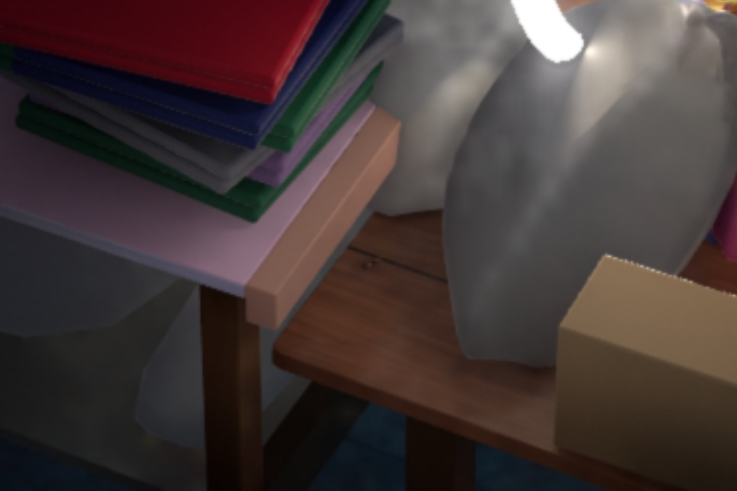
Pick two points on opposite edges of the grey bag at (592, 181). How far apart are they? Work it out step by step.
Real size ≈ 27.8 cm
Endpoints: (469, 120), (703, 237)
Size in the image = sqrt((703 - 469)^2 + (237 - 120)^2) = 262 px
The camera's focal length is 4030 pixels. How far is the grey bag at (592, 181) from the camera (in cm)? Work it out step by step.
Distance = focal length * real size / size in the image = 4030 * 27.8 / 262 = 427.6 cm
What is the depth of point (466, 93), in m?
4.327
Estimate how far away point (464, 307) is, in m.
4.160
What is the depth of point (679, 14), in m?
4.334
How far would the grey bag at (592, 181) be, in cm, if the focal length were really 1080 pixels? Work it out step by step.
Distance = focal length * real size / size in the image = 1080 * 27.8 / 262 = 114.6 cm
